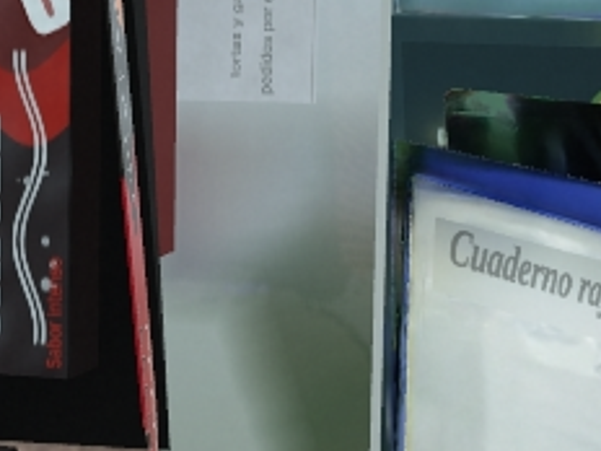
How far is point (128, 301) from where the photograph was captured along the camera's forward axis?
7.87 inches

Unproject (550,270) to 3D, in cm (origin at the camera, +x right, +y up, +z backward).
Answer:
(7.9, -1.4, -30.7)

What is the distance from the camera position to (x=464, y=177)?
31.4 cm

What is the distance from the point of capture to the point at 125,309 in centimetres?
20.0

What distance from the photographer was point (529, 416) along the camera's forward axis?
312 mm

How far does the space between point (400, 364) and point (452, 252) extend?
0.136 ft

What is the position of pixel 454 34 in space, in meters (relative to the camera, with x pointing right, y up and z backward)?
(0.058, 0.072, -0.364)

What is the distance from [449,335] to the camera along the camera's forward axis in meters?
0.318

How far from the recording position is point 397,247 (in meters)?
0.322

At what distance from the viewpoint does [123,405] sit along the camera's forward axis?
0.659 feet

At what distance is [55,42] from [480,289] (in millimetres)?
179

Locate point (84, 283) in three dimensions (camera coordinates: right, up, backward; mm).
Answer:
(-40, -11, -186)

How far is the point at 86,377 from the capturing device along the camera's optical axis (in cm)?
20.2

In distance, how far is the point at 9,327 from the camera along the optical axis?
18.4 centimetres
